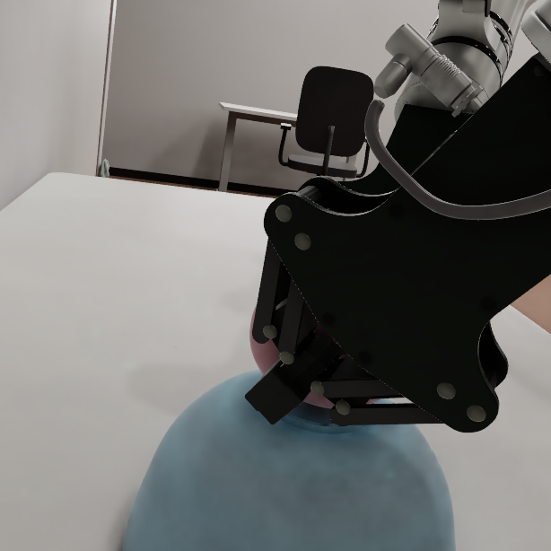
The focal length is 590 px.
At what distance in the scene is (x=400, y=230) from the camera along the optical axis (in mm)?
162

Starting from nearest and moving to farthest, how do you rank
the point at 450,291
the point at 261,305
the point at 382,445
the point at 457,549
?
the point at 450,291
the point at 261,305
the point at 382,445
the point at 457,549

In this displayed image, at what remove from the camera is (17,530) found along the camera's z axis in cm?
27.6

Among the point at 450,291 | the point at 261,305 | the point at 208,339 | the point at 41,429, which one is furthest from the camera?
the point at 208,339

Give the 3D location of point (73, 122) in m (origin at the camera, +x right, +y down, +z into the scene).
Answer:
(-0.404, -0.309, 1.184)

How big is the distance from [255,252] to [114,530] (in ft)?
1.575

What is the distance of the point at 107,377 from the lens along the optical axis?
408 mm

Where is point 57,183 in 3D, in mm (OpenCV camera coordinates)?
(-341, -147, 941)

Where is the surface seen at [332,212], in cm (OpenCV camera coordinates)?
(1.7, -1.9, 17.2)

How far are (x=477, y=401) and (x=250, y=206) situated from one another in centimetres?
84.5

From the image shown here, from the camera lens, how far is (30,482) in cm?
30.5

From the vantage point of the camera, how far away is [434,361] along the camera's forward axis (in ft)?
0.567

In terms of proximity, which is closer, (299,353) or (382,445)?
(299,353)

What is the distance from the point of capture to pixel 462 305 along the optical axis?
0.533 feet

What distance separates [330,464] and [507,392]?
291 millimetres

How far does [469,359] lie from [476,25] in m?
0.261

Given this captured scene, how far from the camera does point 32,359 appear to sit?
416 millimetres

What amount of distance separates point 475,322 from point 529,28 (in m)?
0.077

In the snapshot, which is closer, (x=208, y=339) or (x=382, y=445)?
(x=382, y=445)

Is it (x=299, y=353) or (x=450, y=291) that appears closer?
(x=450, y=291)

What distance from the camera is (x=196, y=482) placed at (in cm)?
23.8

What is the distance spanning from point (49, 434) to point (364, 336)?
23.0 cm

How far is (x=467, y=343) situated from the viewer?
0.544 ft
